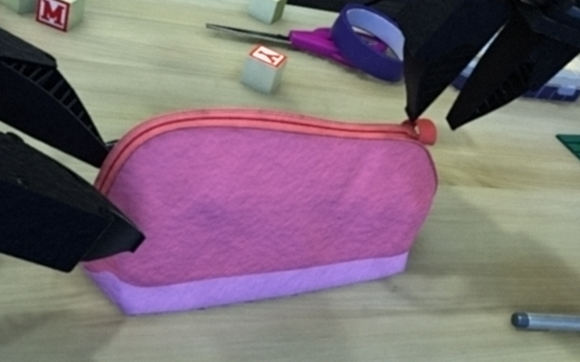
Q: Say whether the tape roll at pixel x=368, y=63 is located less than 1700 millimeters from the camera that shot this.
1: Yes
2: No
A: 1
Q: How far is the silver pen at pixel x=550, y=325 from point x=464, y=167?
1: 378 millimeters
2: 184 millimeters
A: 2
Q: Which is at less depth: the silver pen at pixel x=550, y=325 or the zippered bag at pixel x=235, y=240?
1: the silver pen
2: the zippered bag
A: 2
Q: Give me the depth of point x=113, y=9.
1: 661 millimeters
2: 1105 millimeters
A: 1
